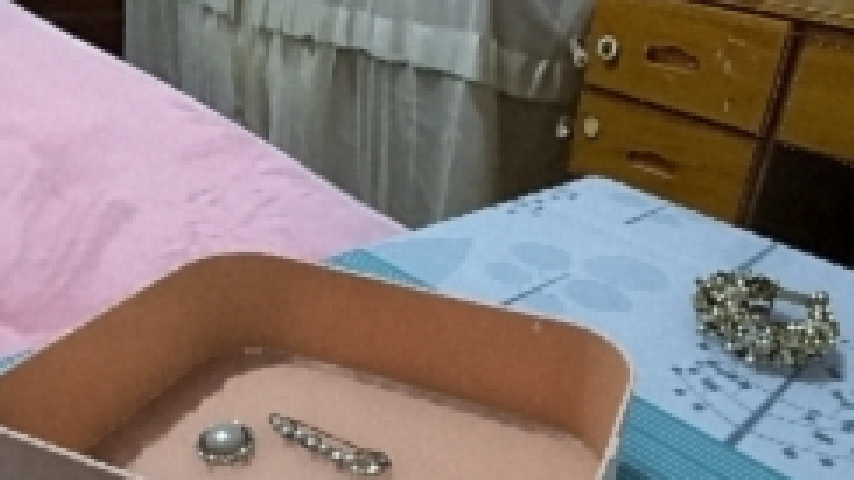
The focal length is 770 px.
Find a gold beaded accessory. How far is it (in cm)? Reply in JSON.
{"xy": [715, 292], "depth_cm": 36.9}
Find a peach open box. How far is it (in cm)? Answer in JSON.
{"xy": [512, 457], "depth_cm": 28.2}
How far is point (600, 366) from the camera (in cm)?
27.3
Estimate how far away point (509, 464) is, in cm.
27.8
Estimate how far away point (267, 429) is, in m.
0.287
